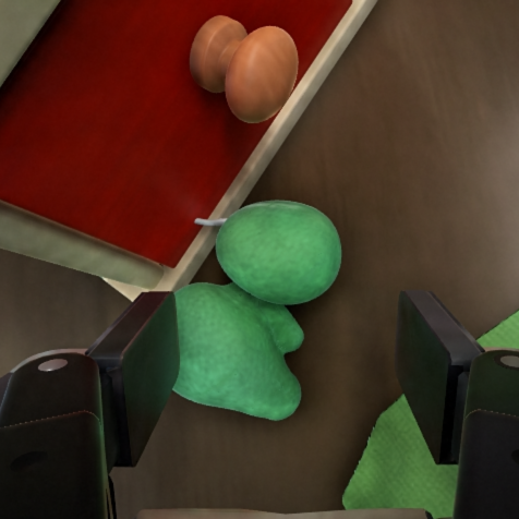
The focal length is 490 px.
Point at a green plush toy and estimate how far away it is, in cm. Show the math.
Position in the image: (274, 248)
Endpoints: (222, 407), (279, 200)
Apparent size = √((279 - 222)² + (407 - 200)²) = 215 px
Real size ≈ 6.2 cm
Distance from the camera = focal length × real size / apparent size = 490 × 6.2 / 215 = 14.1 cm
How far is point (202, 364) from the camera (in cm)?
13.4
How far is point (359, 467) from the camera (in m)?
0.144
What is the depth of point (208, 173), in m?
0.153
